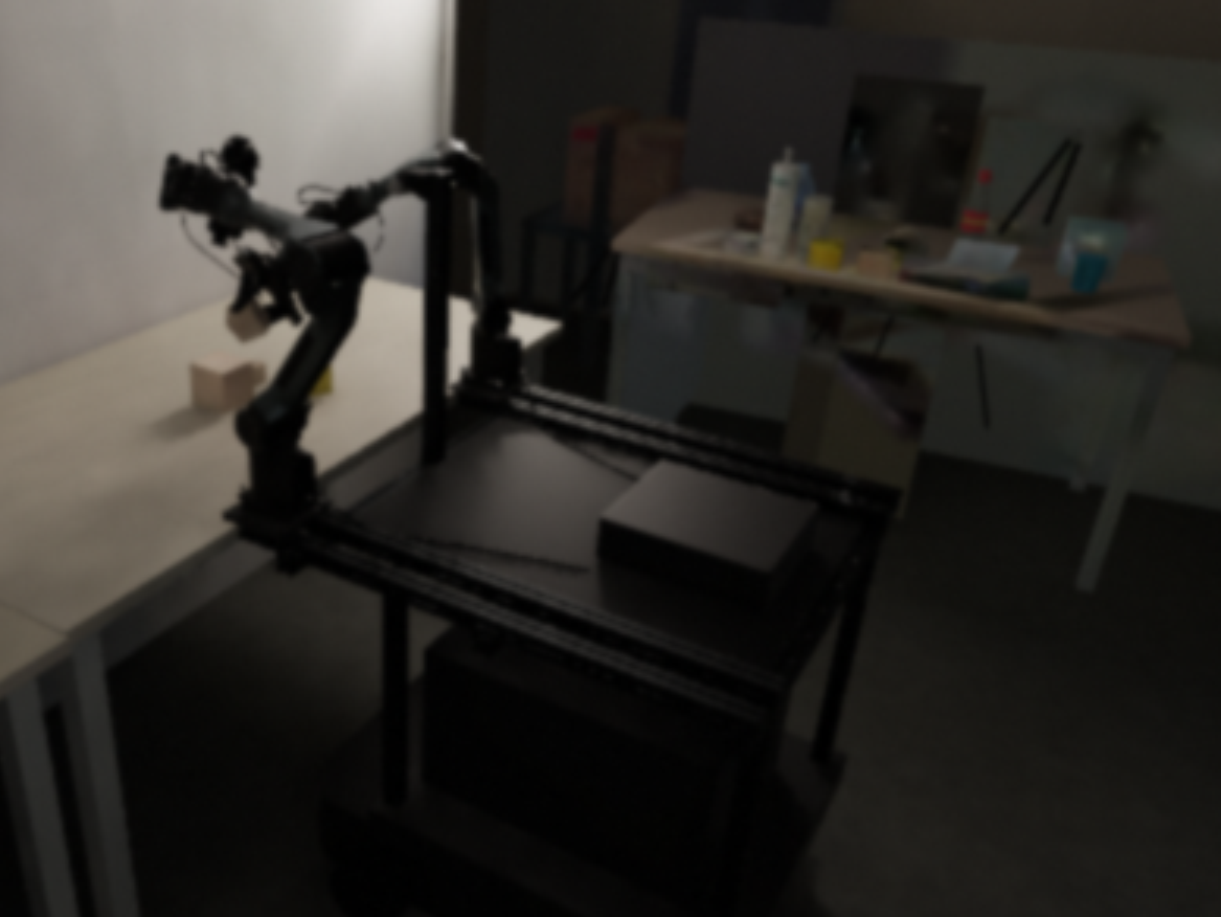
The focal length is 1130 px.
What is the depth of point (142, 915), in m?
1.968
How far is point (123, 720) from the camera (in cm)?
241.1
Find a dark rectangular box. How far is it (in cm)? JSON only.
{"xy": [663, 538], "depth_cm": 159.9}
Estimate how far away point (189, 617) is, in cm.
275.2
